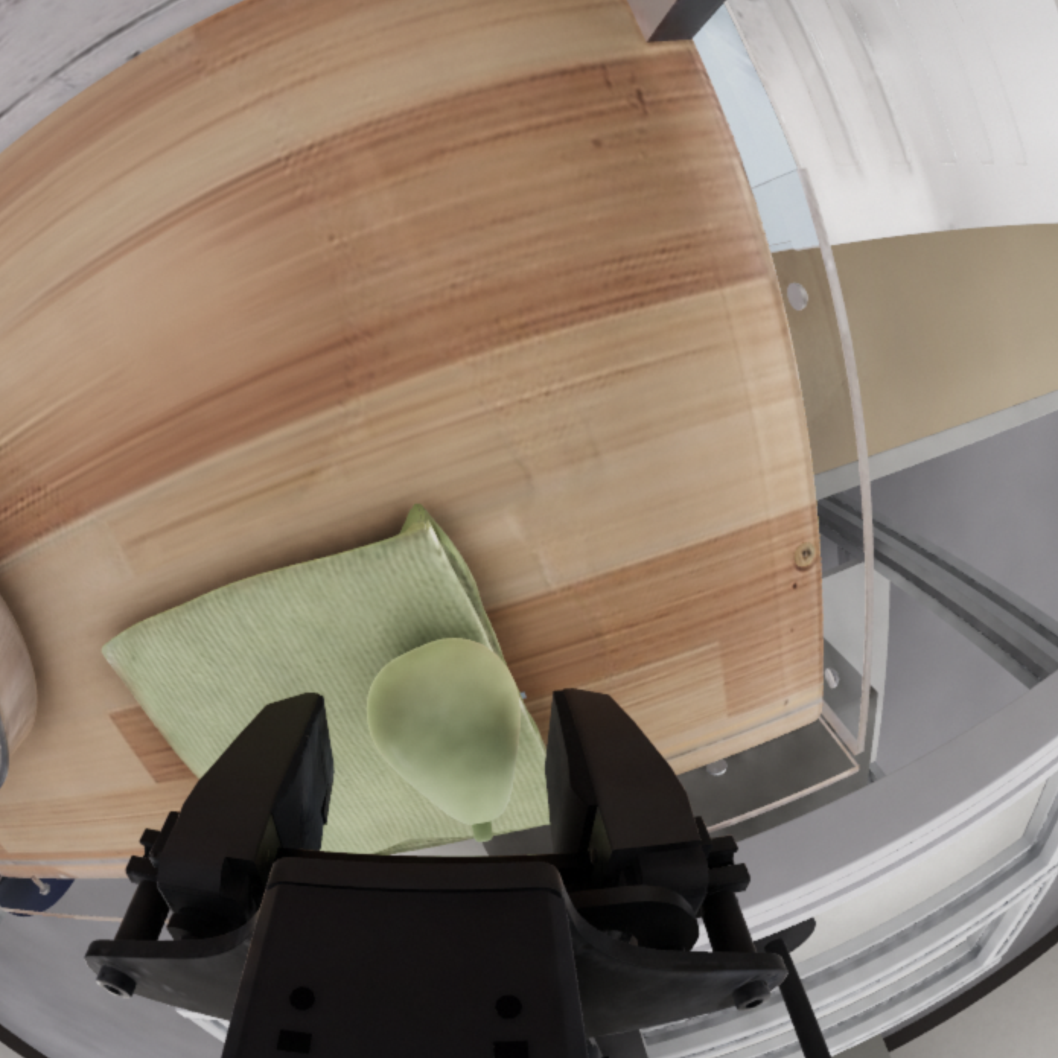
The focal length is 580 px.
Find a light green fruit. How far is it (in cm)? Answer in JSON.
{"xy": [455, 751], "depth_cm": 11.3}
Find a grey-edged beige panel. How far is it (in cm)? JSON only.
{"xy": [947, 442], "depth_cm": 20.6}
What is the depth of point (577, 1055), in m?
0.031
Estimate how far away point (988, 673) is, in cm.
80.3
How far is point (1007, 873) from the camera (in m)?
0.266
